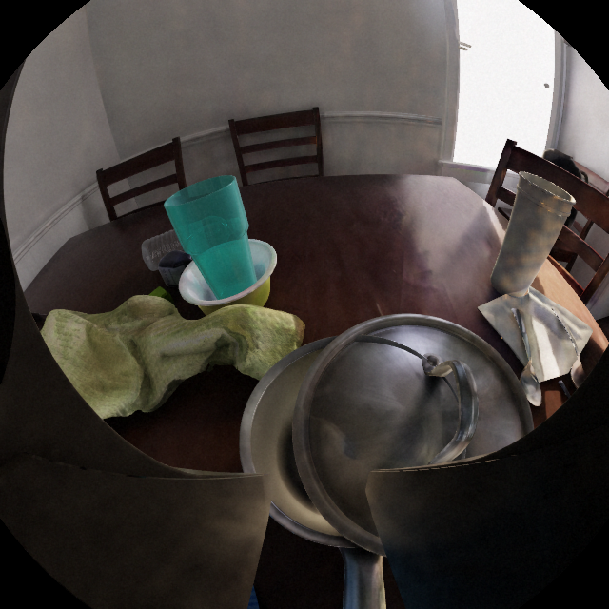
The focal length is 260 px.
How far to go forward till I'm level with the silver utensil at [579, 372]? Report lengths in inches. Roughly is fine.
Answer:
5 in
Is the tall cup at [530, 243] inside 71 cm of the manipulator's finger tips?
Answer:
yes
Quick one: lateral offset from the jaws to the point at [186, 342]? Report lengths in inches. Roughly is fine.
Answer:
left 5 in
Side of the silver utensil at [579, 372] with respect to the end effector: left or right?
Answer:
right
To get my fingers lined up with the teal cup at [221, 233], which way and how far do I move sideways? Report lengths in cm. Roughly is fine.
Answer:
left 9 cm
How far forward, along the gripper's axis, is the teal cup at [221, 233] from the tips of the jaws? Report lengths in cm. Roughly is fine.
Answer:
19 cm
